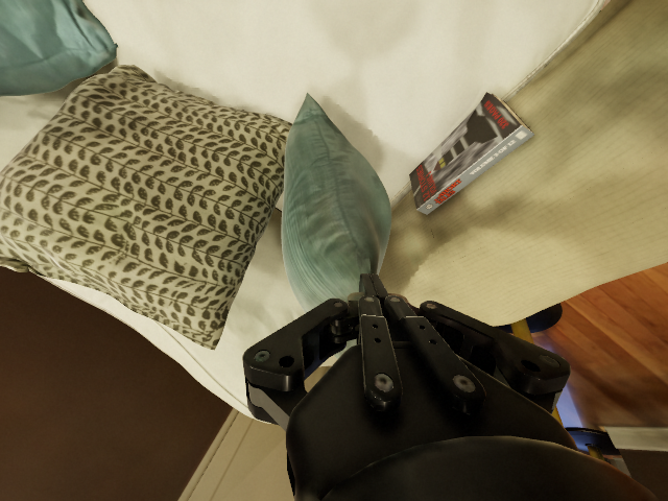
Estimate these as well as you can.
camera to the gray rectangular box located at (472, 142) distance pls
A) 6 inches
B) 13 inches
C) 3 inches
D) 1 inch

B) 13 inches

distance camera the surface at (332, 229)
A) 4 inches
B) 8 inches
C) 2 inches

B) 8 inches

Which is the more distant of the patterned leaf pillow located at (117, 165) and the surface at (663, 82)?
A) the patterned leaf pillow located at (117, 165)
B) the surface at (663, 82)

A) the patterned leaf pillow located at (117, 165)

